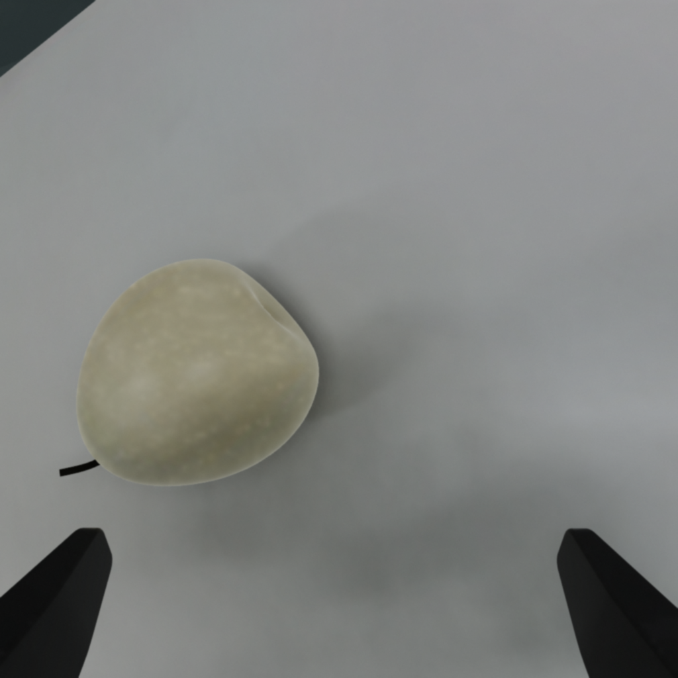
The remaining forward travel before the fingers are even with pixel (245, 426) is 5 cm.
Relative to the gripper's fingertips, the pale yellow pear at (179, 364) is positioned 4 cm left, 1 cm up and 5 cm forward.
The left/right gap between the gripper fingers and pixel (245, 426) measures 3 cm left.
